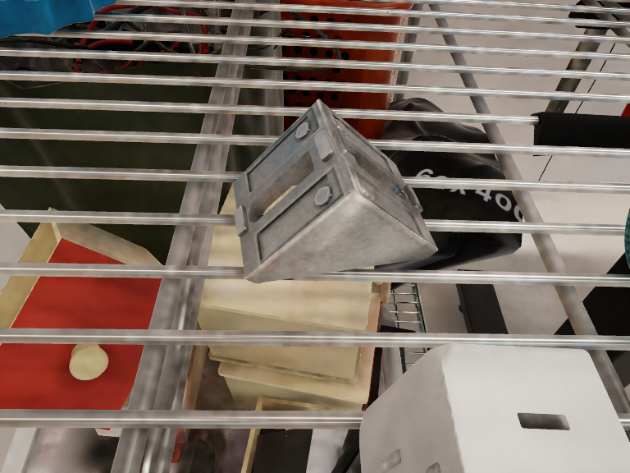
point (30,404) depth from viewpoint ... 0.295m
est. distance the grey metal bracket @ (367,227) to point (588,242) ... 1.190m
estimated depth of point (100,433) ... 0.468m
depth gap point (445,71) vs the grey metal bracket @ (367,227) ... 0.096m
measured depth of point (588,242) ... 1.104m
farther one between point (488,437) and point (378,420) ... Point (378,420)
